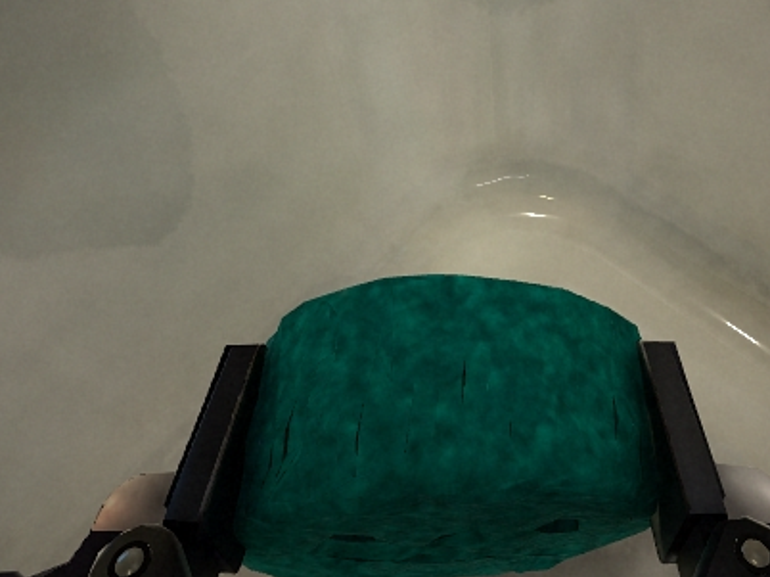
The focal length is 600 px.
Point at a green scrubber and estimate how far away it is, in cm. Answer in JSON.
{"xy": [495, 432], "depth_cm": 9.3}
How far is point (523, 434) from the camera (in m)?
0.094
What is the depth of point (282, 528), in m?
0.100
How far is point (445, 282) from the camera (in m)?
0.107
